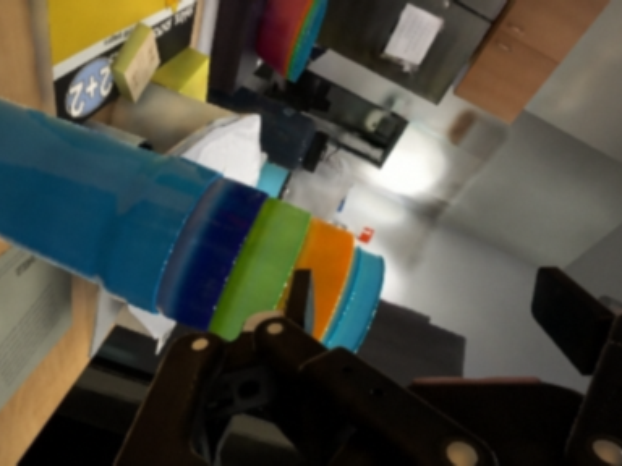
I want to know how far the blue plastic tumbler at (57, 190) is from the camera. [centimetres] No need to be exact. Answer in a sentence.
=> In this image, the depth of the blue plastic tumbler at (57, 190) is roughly 20 cm.
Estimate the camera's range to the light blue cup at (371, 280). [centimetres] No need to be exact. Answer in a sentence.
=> The light blue cup at (371, 280) lies at roughly 22 cm from the camera.
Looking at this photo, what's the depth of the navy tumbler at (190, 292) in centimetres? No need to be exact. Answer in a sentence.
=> From the lens, the navy tumbler at (190, 292) is about 20 cm away.
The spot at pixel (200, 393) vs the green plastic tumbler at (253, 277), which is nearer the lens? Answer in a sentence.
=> Between the spot at pixel (200, 393) and the green plastic tumbler at (253, 277), the one closer to the camera is the spot at pixel (200, 393).
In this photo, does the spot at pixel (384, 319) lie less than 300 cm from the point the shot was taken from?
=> Yes
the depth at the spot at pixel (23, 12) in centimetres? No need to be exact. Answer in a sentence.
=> The spot at pixel (23, 12) lies at roughly 26 cm from the camera.
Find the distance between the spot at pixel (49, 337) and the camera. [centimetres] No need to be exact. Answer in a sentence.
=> The scene depth at the spot at pixel (49, 337) is 49 cm.
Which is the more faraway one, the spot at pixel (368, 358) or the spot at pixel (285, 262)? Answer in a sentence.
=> Ranking the spot at pixel (368, 358) and the spot at pixel (285, 262) by depth, the farther comes out as the spot at pixel (368, 358).
